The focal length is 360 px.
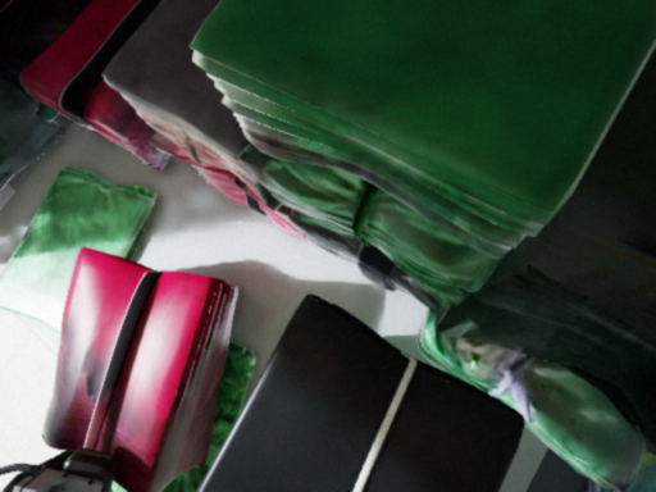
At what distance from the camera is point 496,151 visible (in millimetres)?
142

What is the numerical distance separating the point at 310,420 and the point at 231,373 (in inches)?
9.80

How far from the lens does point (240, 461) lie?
10.74 inches

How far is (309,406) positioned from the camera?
0.903ft

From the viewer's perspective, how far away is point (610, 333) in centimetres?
26.3

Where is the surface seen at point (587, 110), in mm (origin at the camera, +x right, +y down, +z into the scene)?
(99, -52, 139)

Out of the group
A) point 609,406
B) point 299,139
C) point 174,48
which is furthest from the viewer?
point 174,48

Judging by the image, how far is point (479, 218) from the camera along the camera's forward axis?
180 mm

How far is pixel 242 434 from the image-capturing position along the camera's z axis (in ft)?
0.910

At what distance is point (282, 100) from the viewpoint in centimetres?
18.2

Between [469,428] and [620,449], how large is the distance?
0.476 feet

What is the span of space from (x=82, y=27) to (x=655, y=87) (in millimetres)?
705

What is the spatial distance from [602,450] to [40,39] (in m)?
0.878

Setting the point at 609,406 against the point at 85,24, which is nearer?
the point at 609,406

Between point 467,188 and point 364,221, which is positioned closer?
point 467,188

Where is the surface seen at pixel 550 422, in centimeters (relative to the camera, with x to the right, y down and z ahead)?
(18.8, 14.9, 30.8)

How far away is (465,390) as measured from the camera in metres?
0.262
